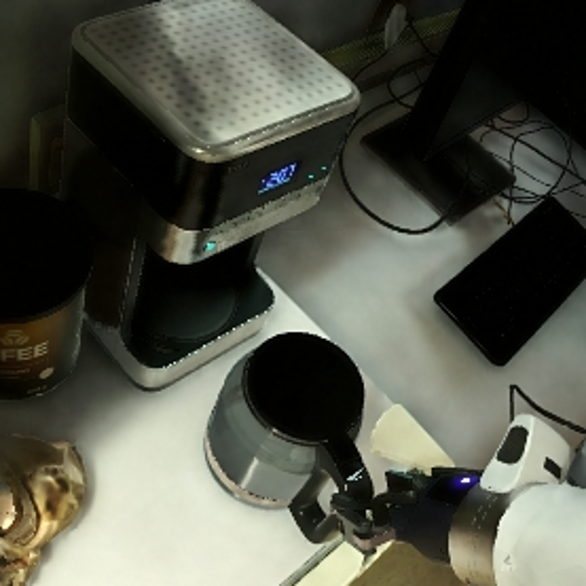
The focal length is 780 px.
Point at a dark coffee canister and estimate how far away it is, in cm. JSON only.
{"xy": [3, 299], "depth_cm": 71.1}
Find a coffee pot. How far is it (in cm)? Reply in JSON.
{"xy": [282, 434], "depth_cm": 70.7}
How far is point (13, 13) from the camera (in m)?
0.657
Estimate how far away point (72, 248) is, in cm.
75.7
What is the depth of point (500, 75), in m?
1.082
